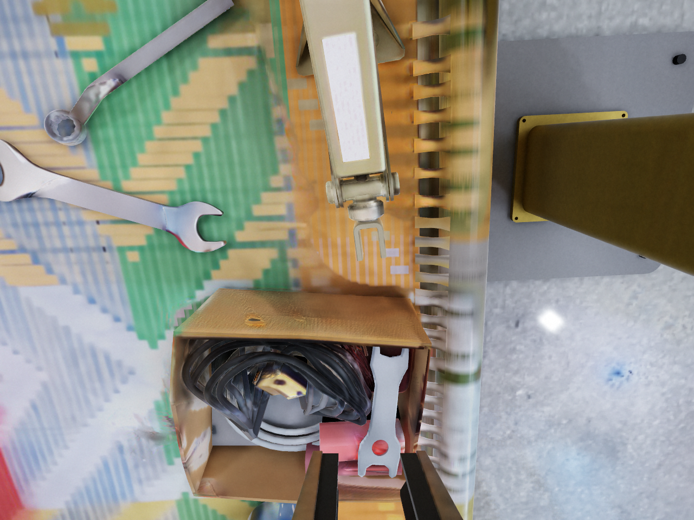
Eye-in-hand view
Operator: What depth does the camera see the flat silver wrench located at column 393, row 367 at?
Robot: 298 mm
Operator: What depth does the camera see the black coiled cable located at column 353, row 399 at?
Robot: 292 mm
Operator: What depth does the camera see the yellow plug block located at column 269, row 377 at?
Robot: 284 mm
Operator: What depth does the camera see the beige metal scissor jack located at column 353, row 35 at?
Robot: 187 mm
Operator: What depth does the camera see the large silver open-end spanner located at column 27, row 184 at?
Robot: 321 mm
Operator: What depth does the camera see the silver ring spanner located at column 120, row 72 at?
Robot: 286 mm
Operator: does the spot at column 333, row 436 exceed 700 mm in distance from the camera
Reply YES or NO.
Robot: NO
